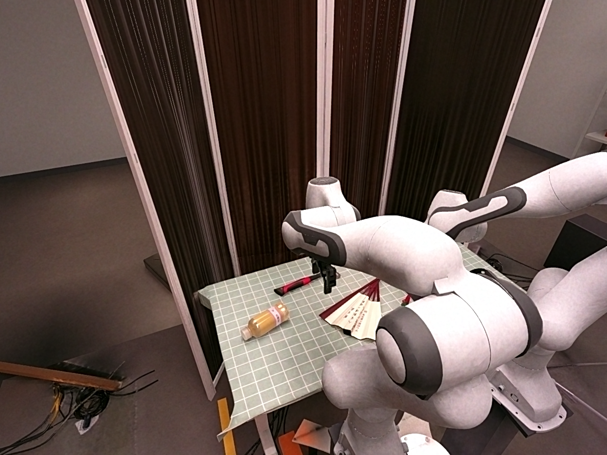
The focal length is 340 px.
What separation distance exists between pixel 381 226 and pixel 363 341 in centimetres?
77.7

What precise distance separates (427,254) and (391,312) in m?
0.088

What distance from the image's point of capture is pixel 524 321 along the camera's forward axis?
16.38 inches

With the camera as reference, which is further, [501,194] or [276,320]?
[276,320]

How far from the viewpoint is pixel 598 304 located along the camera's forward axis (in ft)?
2.415

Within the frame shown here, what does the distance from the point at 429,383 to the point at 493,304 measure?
126 millimetres

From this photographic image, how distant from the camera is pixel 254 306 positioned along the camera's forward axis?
1323mm

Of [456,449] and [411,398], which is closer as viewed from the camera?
[411,398]

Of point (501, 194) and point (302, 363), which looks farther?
point (302, 363)

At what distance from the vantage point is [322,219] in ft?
2.416

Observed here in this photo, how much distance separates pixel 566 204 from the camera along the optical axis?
2.439 feet

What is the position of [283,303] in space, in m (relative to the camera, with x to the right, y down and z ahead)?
(-0.078, 0.299, 1.336)

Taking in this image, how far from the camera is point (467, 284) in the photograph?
1.460 feet

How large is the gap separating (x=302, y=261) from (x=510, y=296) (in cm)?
114.4

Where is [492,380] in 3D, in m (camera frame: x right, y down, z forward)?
(0.571, 0.461, 1.020)

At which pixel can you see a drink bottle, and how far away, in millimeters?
(274, 314), 1215 millimeters

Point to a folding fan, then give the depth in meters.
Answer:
[350,317], 1.243 meters

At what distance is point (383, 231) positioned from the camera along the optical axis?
1.686ft

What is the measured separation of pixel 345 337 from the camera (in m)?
1.201
